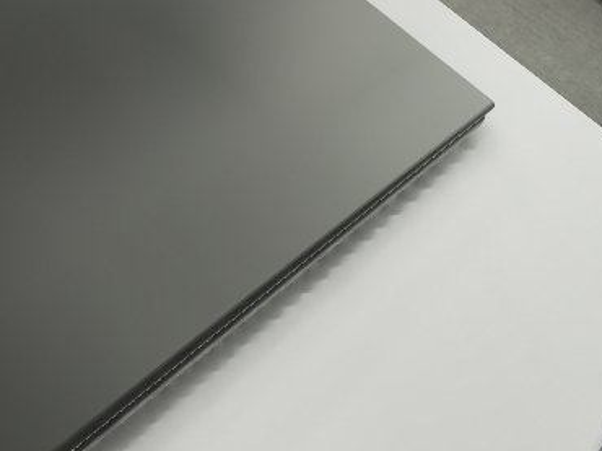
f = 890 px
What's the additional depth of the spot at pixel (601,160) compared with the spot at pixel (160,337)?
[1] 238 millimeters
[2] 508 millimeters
[1] 238 millimeters
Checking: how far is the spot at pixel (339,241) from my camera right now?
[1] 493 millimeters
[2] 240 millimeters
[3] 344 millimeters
[3] 344 millimeters
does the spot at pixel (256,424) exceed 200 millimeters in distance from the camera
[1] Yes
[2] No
[1] Yes
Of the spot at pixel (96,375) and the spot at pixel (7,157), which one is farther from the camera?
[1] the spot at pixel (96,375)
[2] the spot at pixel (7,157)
[2] the spot at pixel (7,157)
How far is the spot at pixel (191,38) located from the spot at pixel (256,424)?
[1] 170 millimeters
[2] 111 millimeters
[1] 170 millimeters
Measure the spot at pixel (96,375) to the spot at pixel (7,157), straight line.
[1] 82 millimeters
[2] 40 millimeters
[1] 82 millimeters
